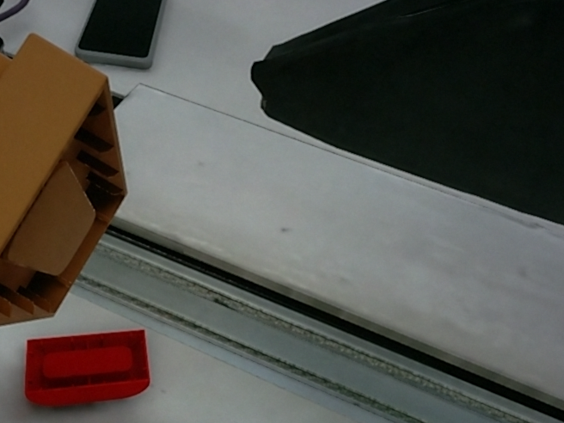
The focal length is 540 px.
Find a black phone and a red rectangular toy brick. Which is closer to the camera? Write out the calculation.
Black phone: at (107, 37), depth ≈ 50.6 cm
Red rectangular toy brick: at (53, 372), depth ≈ 28.6 cm
Compare the depths: 28.6 < 50.6
Closer: red rectangular toy brick
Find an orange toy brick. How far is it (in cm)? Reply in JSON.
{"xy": [21, 180], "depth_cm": 5.6}
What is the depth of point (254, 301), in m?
0.376
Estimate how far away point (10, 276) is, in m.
0.099
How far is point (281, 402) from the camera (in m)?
0.313
